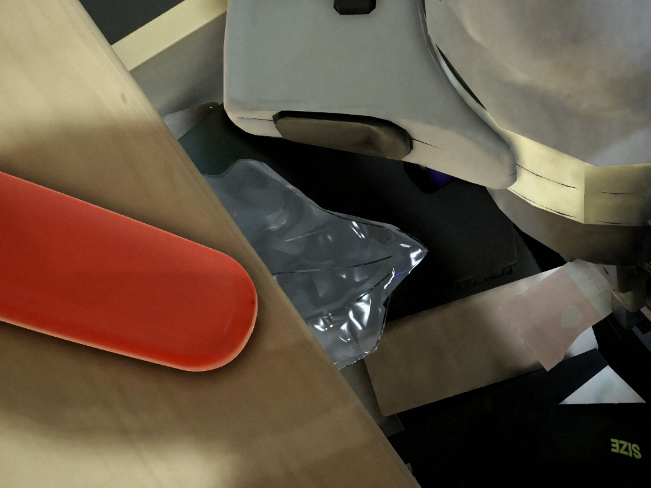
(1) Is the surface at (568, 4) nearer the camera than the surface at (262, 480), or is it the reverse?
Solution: the surface at (568, 4)
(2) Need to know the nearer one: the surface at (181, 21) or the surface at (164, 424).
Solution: the surface at (164, 424)
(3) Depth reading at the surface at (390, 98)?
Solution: about 62.0 centimeters
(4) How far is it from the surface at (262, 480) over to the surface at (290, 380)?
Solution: about 3.1 centimeters
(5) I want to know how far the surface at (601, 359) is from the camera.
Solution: about 104.6 centimeters
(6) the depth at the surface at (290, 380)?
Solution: about 86.4 centimeters
